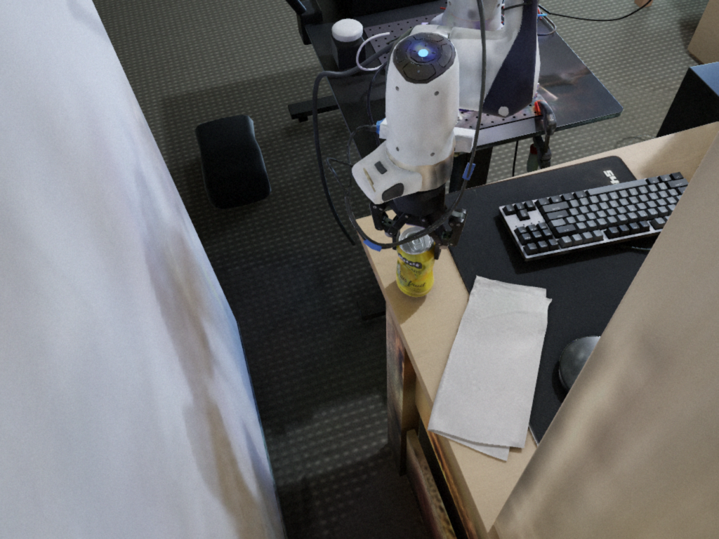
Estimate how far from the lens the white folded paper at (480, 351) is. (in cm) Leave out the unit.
92.3
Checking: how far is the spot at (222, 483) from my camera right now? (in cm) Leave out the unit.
91.8
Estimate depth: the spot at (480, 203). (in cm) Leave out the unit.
111.6
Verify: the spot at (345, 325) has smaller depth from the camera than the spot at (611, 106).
no
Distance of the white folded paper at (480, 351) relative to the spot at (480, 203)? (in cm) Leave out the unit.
32.2
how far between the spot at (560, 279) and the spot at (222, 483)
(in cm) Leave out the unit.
64.7
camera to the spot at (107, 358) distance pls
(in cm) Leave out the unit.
56.3
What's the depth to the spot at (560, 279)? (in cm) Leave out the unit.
100.2
